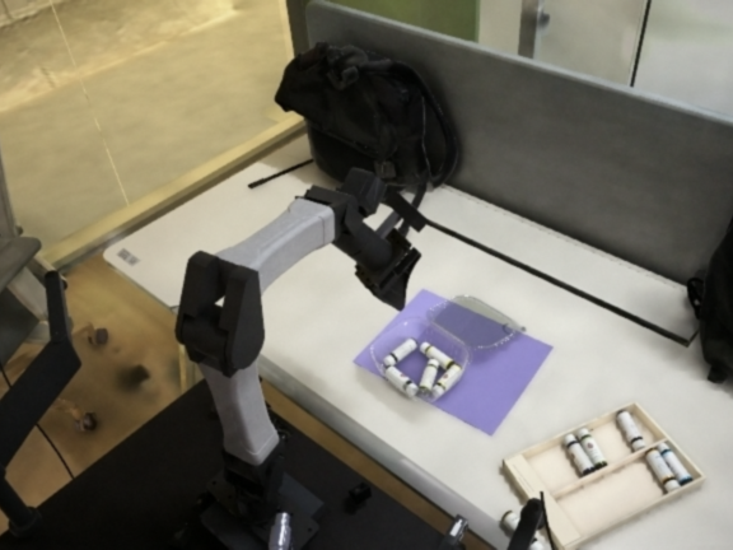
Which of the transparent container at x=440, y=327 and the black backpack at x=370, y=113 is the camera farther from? The black backpack is further.
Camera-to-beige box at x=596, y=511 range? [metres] It's 1.12 m away.
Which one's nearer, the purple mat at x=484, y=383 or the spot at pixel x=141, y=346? The purple mat at x=484, y=383 is nearer the lens.
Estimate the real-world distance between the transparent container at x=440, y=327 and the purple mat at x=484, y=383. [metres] Just about 0.14 m.
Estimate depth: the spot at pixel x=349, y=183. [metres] About 1.04 m from the camera.
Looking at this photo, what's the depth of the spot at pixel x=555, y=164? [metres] Depth: 1.58 m.
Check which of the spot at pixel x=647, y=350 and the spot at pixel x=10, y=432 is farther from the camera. Looks like the spot at pixel x=647, y=350.
